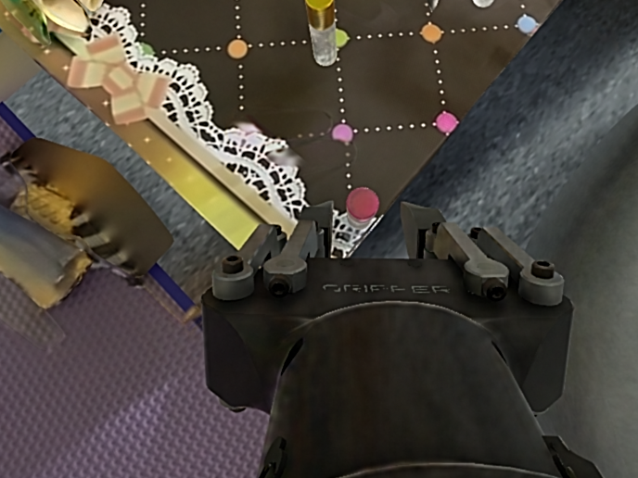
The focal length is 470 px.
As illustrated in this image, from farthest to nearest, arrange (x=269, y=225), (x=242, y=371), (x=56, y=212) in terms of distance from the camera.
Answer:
1. (x=56, y=212)
2. (x=269, y=225)
3. (x=242, y=371)

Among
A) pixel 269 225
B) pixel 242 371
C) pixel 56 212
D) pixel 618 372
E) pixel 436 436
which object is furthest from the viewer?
pixel 56 212

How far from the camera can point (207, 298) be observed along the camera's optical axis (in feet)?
0.398

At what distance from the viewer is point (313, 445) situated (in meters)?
0.066

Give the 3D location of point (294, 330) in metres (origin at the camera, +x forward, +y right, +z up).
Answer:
(0.104, -0.005, -0.018)

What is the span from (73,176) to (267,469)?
57.3 centimetres

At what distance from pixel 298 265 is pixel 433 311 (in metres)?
0.043

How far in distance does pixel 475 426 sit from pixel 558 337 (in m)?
0.061

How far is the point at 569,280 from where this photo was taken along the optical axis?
1.186ft

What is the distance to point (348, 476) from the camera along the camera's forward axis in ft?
0.154

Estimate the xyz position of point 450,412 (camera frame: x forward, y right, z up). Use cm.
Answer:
(6.5, 1.8, -2.2)

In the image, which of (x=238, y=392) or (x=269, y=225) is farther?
(x=269, y=225)

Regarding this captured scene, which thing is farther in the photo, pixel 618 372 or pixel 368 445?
pixel 618 372

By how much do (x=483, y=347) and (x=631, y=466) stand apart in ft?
1.025

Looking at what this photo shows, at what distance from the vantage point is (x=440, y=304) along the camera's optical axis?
0.117 meters

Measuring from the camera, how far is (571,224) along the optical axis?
0.394 metres

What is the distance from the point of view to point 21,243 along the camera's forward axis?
0.541 m

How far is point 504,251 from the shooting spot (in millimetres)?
132

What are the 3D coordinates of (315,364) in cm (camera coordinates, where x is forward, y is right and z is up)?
(8.4, 0.0, -2.0)

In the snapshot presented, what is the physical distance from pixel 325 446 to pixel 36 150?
0.636 m

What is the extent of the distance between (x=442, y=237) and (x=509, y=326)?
48 mm

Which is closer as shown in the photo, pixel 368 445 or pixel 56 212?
pixel 368 445

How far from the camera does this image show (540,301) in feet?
0.374
